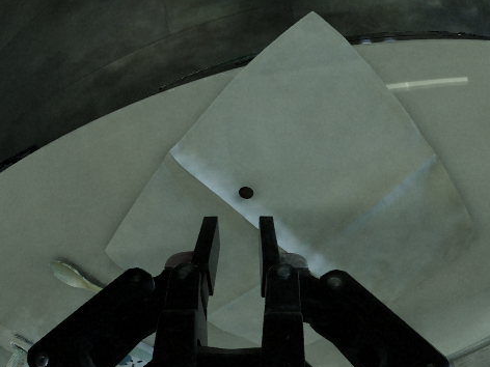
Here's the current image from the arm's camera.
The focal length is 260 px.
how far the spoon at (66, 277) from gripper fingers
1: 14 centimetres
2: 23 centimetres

2

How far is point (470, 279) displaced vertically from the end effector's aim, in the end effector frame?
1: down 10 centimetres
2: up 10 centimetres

1

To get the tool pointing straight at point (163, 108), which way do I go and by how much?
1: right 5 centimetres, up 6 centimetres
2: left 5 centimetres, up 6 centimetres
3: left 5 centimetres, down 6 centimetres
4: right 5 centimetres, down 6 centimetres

2

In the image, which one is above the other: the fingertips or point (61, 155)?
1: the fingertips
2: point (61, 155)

2

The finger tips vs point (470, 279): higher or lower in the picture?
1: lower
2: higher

2

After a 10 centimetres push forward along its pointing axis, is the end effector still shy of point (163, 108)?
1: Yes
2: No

2

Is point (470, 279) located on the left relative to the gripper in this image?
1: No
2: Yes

1

